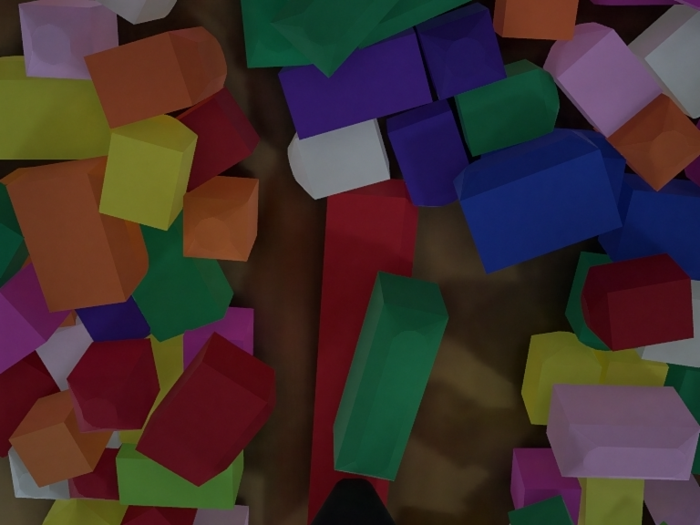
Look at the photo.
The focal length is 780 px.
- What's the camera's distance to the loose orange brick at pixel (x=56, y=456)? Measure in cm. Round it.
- Roughly 10 cm.
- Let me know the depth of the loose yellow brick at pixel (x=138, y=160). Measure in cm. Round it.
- About 9 cm from the camera.
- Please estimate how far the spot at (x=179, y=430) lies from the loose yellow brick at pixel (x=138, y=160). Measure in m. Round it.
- Looks like 0.03 m.
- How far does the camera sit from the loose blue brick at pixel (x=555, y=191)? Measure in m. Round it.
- Around 0.09 m.
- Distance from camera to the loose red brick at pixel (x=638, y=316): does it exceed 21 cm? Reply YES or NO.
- NO
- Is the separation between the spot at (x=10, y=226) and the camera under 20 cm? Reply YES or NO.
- YES
